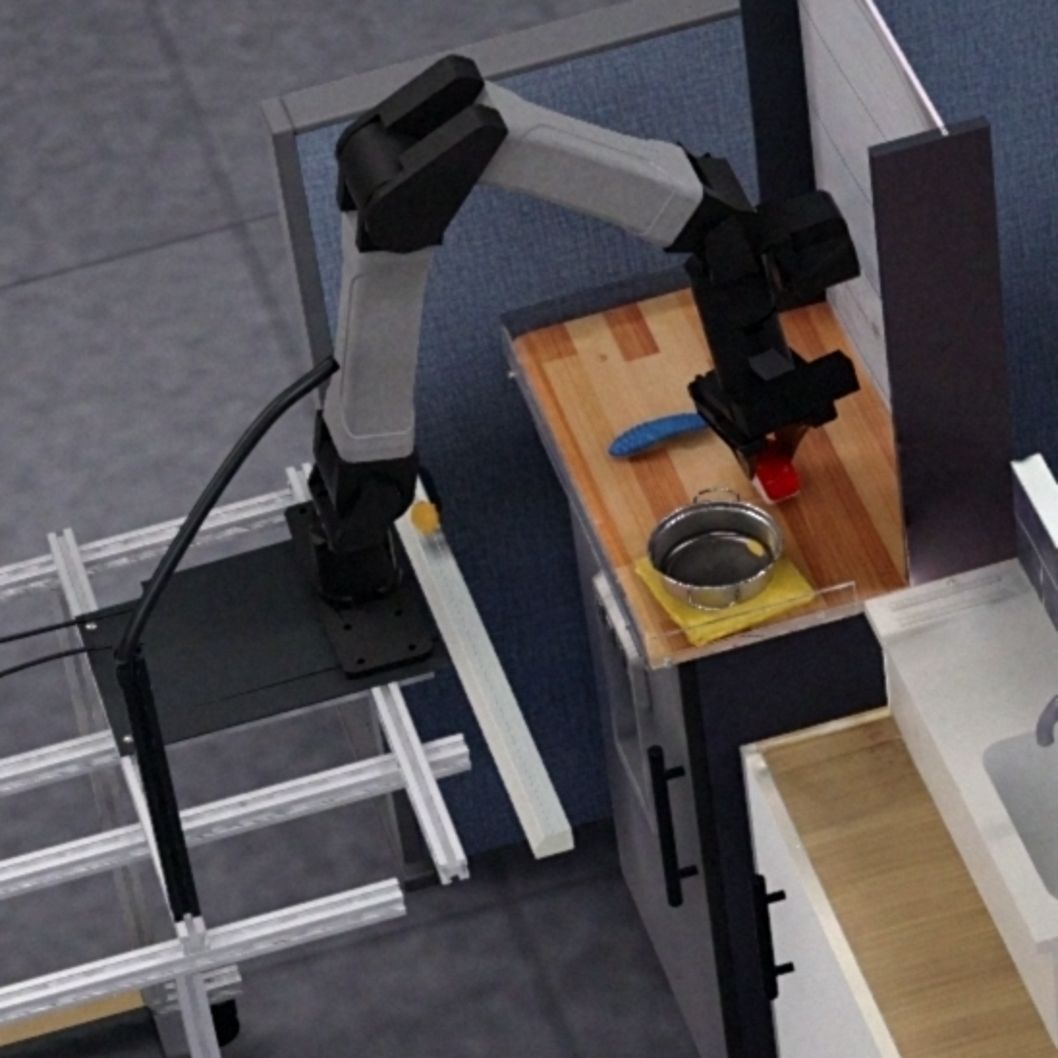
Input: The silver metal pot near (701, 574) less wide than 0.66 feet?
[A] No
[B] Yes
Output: [B] Yes
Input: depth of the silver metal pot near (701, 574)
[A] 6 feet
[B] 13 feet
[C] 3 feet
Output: [B] 13 feet
